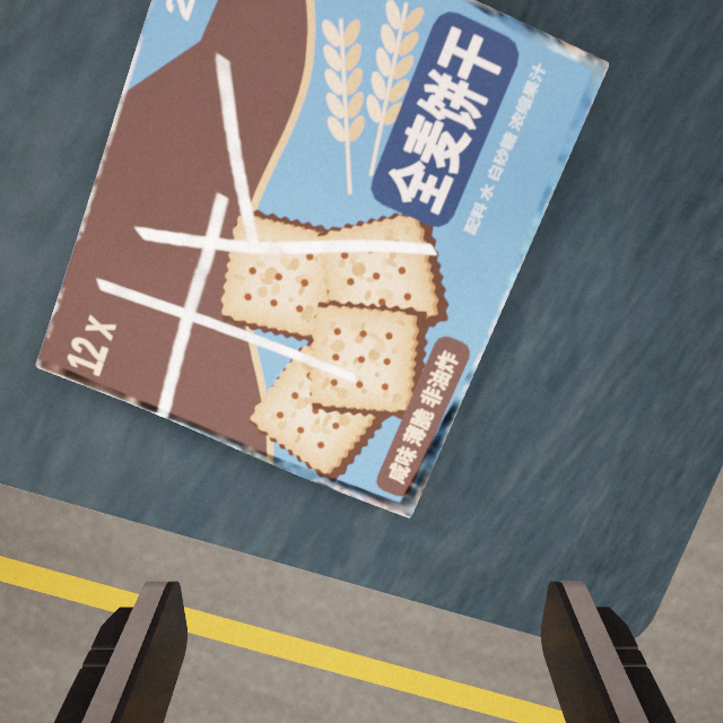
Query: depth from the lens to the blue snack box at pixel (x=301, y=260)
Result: 7.8 in.
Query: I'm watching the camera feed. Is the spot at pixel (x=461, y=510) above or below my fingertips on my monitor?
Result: Above.
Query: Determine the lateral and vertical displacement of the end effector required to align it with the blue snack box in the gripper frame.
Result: 0.8 in to the left; 2.4 in up.
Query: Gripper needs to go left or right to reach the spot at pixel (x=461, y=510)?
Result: Right.
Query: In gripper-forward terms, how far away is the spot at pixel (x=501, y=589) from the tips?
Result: 3.9 in.
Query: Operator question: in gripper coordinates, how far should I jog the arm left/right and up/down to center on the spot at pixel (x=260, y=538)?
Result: 1.9 in to the left; 2.9 in down.
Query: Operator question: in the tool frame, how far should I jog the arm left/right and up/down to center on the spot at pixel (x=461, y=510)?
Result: 1.8 in to the right; 2.4 in down.
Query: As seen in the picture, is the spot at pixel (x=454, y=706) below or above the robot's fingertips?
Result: Below.
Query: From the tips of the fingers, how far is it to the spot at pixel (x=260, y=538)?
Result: 5.4 in.
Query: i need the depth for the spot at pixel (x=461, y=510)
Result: 10.6 in.
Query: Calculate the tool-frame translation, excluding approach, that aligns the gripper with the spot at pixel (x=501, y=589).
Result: 2.6 in to the right; 4.0 in down.
